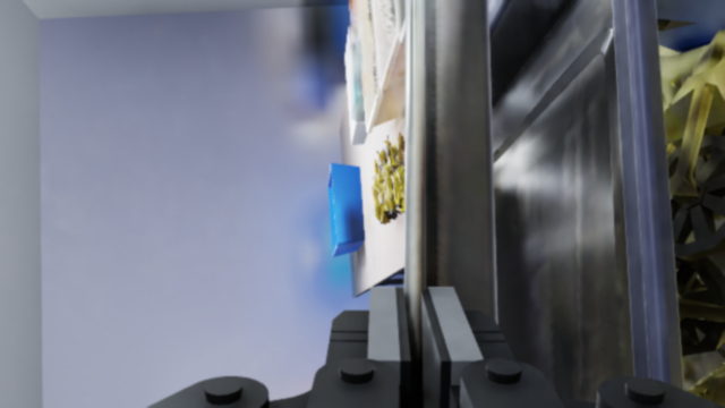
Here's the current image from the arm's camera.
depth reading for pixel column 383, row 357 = 11.1cm
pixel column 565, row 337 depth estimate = 26.3cm
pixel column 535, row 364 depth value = 29.9cm
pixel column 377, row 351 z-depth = 11.3cm
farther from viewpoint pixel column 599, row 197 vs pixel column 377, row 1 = pixel column 377, row 1
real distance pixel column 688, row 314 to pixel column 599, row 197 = 4.5cm
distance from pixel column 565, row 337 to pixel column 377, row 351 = 16.8cm
